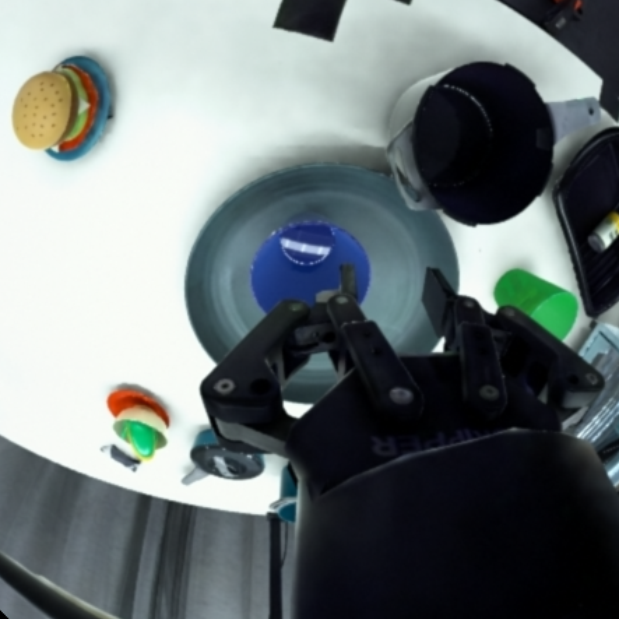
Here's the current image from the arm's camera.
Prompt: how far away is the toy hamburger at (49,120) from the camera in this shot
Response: 15.3cm

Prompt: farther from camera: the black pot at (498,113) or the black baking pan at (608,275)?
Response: the black baking pan

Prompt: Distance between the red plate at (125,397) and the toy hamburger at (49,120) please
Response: 35.6cm

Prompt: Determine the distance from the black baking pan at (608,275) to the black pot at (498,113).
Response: 31.6cm

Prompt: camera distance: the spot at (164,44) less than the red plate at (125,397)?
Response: yep

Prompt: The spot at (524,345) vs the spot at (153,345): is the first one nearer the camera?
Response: yep

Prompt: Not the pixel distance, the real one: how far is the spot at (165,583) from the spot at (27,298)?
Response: 95.8cm

